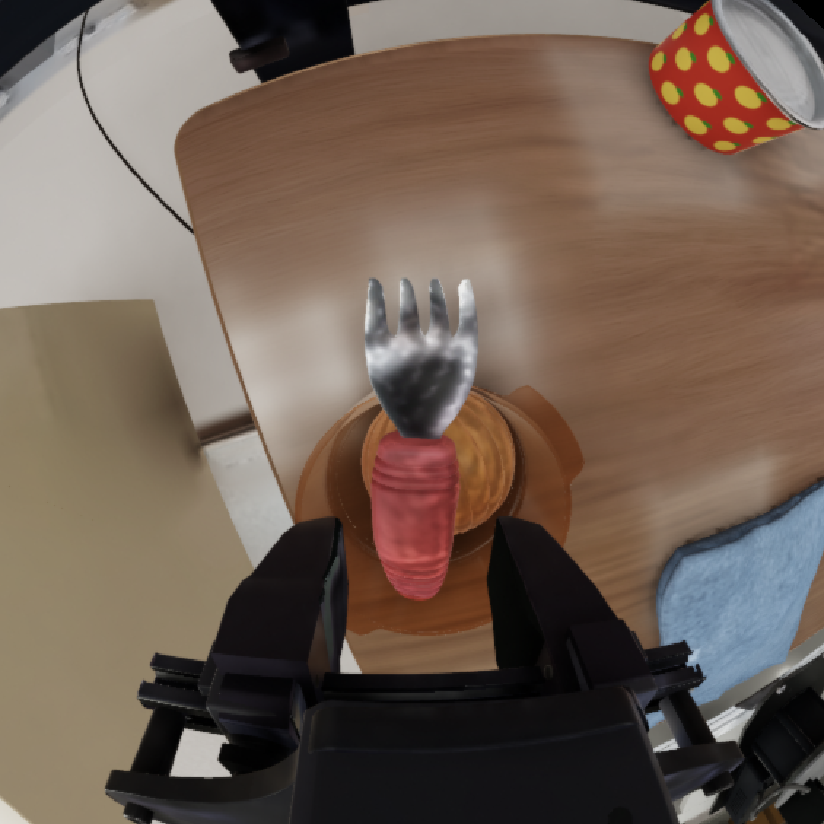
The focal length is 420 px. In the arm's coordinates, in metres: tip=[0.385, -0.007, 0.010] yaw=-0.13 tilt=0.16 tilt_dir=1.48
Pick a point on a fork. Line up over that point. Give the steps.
Fork: at (404, 527)
Spot straight below the gripper: (414, 515)
Gap right in the picture ≈ -0.002 m
Gap up in the picture ≈ -0.004 m
Picture right, in the arm's axes = (cos(yaw), sin(yaw)) = (cos(-0.13), sin(-0.13)) = (0.992, -0.130)
Picture up, in the arm's axes = (-sin(yaw), cos(yaw)) = (0.130, 0.992)
Move = gap right × picture right + gap up × picture up = -0.002 × (0.992, -0.130) + (-0.004) × (0.130, 0.992) = (-0.003, -0.004) m
Goal = tip + move = (0.385, -0.007) + (-0.003, -0.004) = (0.382, -0.011) m
Length of the move = √((-0.003)² + (-0.004)²) = 0.005 m
Lined up before the move (within 0.02 m)? 0.005 < 0.02, so yes
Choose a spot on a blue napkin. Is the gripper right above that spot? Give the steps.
Blue napkin: at (750, 614)
Spot straight below the gripper: (414, 515)
Gap right in the picture ≈ 0.194 m
Gap up in the picture ≈ -0.080 m
Picture right, in the arm's axes = (cos(yaw), sin(yaw)) = (cos(-0.13), sin(-0.13)) = (0.992, -0.130)
Picture up, in the arm's axes = (-sin(yaw), cos(yaw)) = (0.130, 0.992)
Move = gap right × picture right + gap up × picture up = 0.194 × (0.992, -0.130) + (-0.080) × (0.130, 0.992) = (0.182, -0.105) m
Goal = tip + move = (0.385, -0.007) + (0.182, -0.105) = (0.567, -0.112) m
Length of the move = √(0.182² + (-0.105)²) = 0.210 m
Lined up (within 0.02 m)? 0.210 ≥ 0.02, so no
